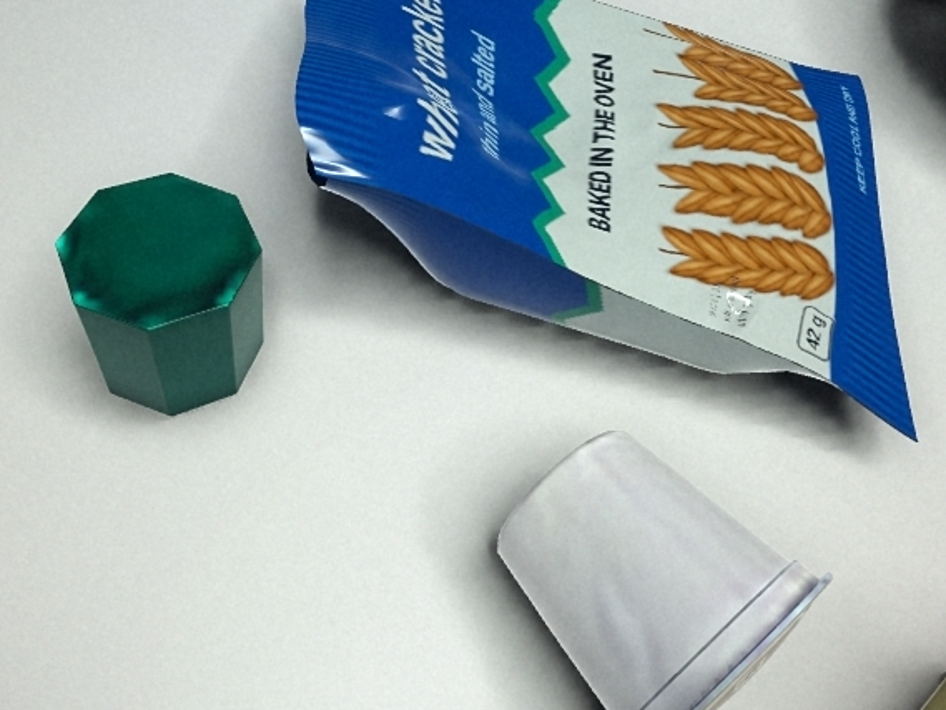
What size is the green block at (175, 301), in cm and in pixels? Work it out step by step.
Real span ≈ 5.2 cm
Endpoints: (134, 181), (211, 402)
Span in the image = √((211 - 134)² + (402 - 181)²) = 234 px
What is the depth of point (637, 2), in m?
0.304
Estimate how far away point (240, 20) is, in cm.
26.3
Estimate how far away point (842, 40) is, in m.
0.310
